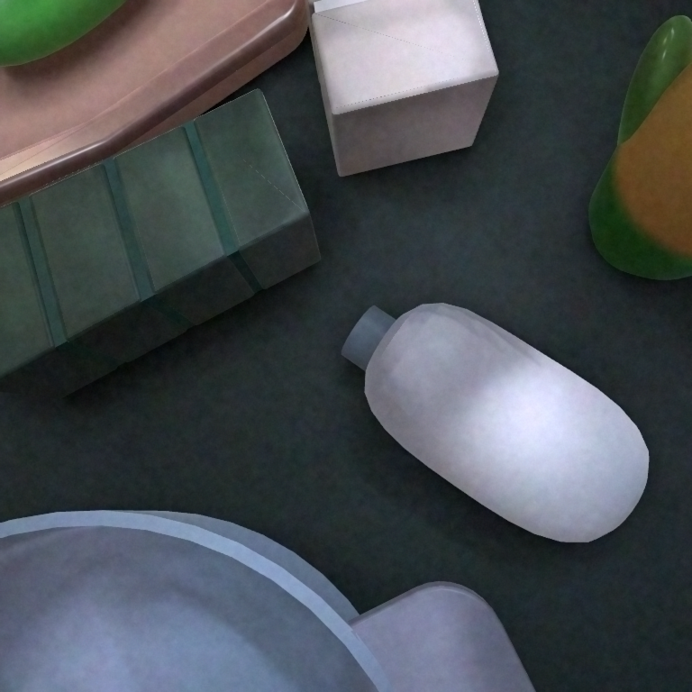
At what distance from the camera does point (5, 156) appear, in mm?
about 147 millimeters

Need depth of the white bottle seen at (456, 412) from the camera. Answer in mm.
about 107 millimeters

The dark green box seen at (177, 263) from the white bottle seen at (456, 412), distance, in mm?
about 71 millimeters

Which of the dark green box seen at (177, 263) and point (62, 141) is at the greater distance from the camera?
point (62, 141)

How far away from the viewer does point (466, 76) sit, in mm?
about 125 millimeters

Out of point (187, 285) and point (13, 133), which one is the farther away?
point (13, 133)

